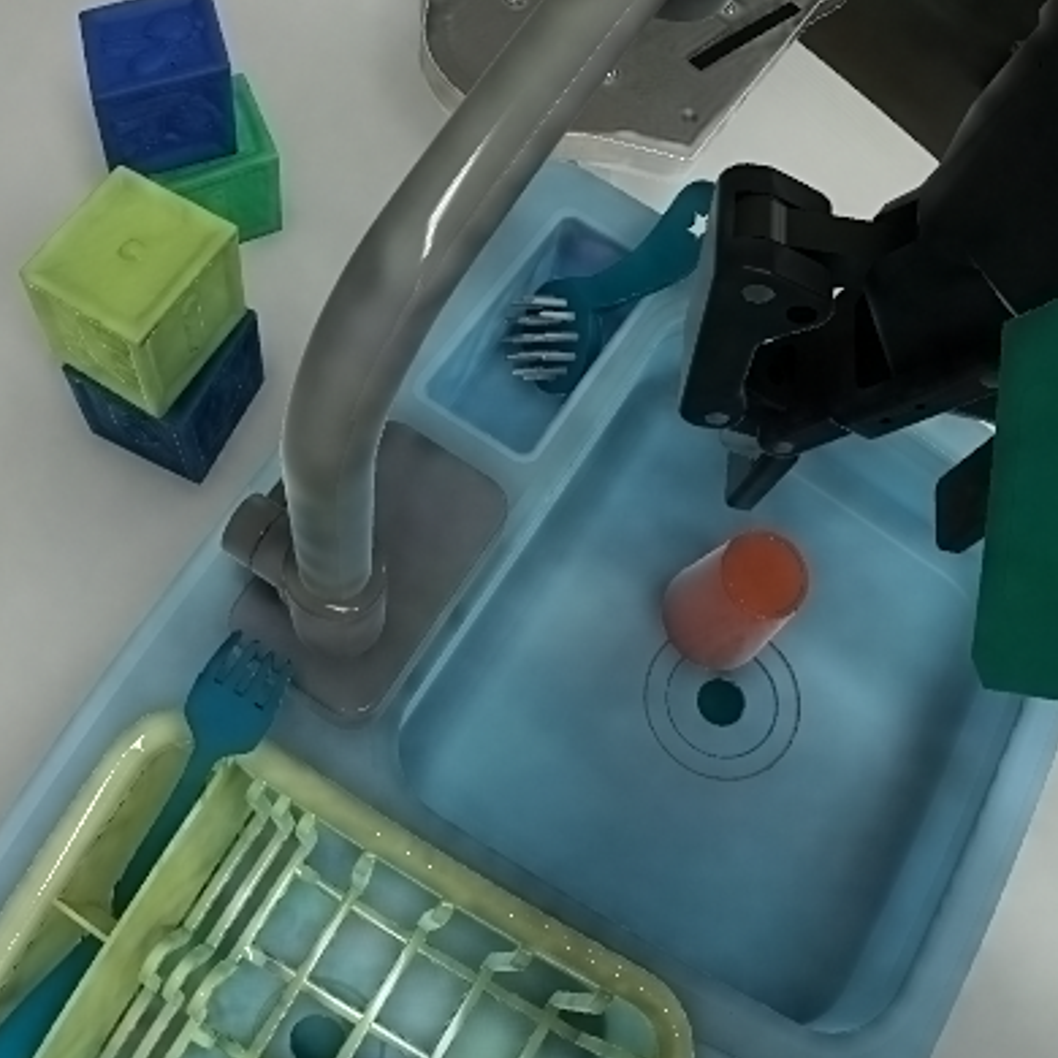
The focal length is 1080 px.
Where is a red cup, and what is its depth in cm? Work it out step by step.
Pixel: (725, 614)
Endpoints: (700, 561), (773, 634)
Apparent size = sqrt((773 - 700)**2 + (634 - 561)**2) = 103 px
Physical size ~ 3.5 cm
Distance = focal length * physical size / apparent size = 1080 * 3.5 / 103 = 36.7 cm
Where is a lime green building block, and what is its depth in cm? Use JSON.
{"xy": [142, 329], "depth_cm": 30.4}
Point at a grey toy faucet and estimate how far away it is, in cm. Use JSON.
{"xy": [394, 543], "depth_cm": 29.6}
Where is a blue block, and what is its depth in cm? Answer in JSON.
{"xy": [185, 69], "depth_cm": 34.5}
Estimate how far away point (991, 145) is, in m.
0.157
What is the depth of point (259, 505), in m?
0.254
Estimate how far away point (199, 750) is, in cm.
26.9
